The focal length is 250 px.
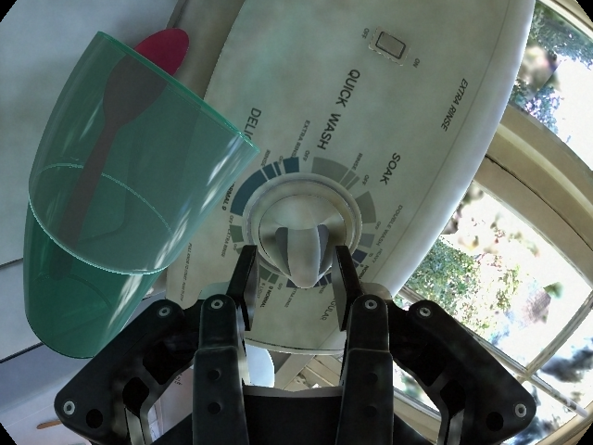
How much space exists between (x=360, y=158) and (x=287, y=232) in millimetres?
57

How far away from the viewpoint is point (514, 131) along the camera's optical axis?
0.798ft

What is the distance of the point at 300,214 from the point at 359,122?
0.191 feet

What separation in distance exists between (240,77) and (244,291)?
11.0 centimetres

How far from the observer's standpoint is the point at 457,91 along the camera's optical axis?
0.112 metres

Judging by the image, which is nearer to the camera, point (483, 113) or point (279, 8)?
point (279, 8)

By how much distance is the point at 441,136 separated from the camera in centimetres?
12.6

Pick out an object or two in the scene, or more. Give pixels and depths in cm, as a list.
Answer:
- washer switch (384, 42): 9.7 cm
- washer timer knob (305, 221): 11.8 cm
- green plastic cup (154, 215): 6.6 cm

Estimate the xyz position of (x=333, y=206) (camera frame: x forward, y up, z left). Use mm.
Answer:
(136, 9, -20)

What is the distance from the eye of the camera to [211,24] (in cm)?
10.7

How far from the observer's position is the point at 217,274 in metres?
0.171

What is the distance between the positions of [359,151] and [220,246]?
4.17 inches

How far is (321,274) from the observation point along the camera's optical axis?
13.7cm

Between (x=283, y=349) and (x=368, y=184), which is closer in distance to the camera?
(x=368, y=184)

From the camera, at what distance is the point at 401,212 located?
5.87 inches

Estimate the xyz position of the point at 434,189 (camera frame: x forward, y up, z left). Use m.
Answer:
(0.144, 0.022, -0.091)

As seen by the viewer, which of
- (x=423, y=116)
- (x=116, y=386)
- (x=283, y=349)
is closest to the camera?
(x=116, y=386)

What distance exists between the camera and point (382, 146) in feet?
0.416
